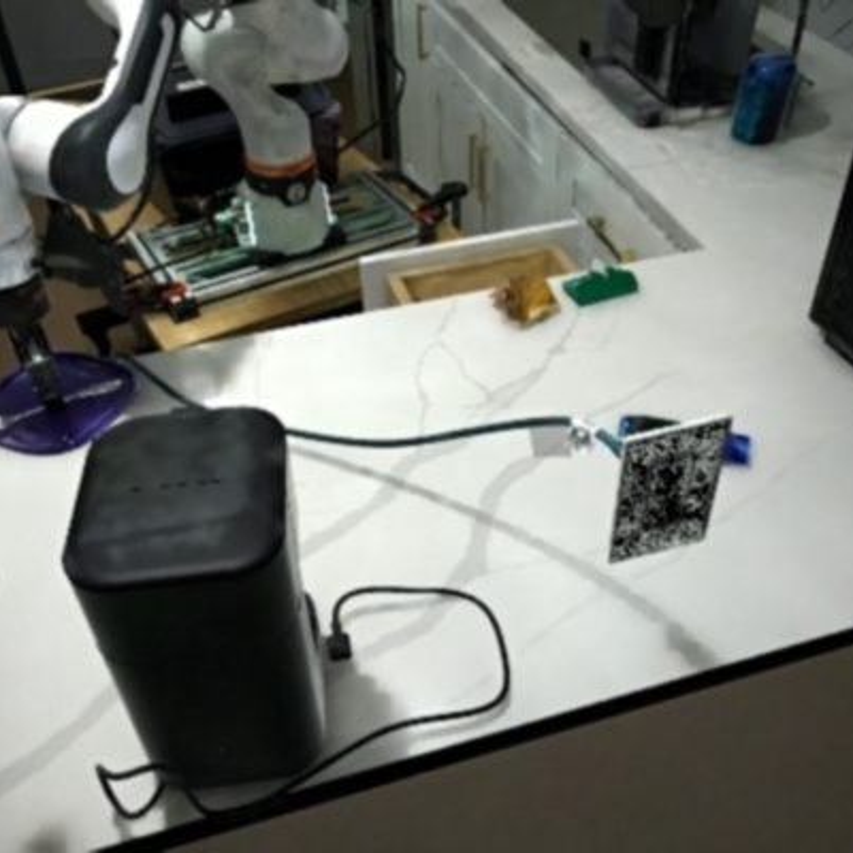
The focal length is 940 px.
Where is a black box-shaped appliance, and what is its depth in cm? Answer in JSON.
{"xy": [212, 485], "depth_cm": 64.5}
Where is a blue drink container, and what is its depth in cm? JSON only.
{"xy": [775, 75], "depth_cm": 151.4}
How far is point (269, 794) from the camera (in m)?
0.743
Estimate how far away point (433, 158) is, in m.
2.751
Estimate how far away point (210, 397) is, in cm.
112.1
